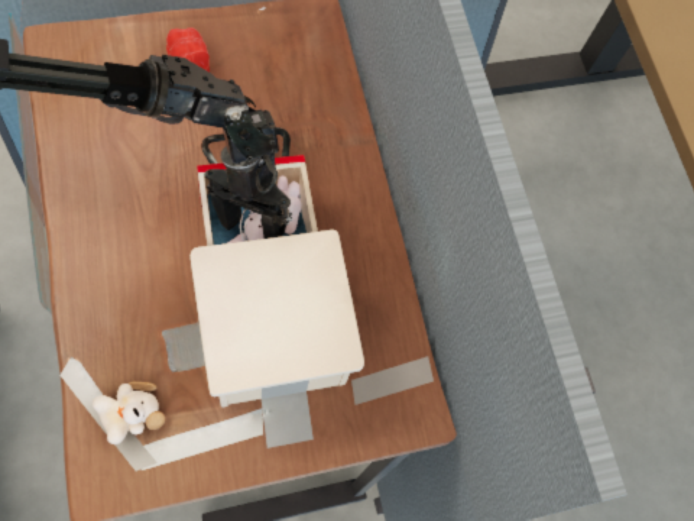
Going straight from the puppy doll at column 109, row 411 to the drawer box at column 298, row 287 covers 9.0 inches.
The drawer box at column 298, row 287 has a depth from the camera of 31.9 inches.
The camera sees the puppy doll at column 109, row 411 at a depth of 32.3 inches.
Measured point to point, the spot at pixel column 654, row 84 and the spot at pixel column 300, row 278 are 23.4 inches apart.
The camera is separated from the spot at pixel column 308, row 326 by 31.3 inches.
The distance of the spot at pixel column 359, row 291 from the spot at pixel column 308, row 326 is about 5.6 inches.
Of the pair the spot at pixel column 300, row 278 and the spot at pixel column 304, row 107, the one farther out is the spot at pixel column 304, row 107.
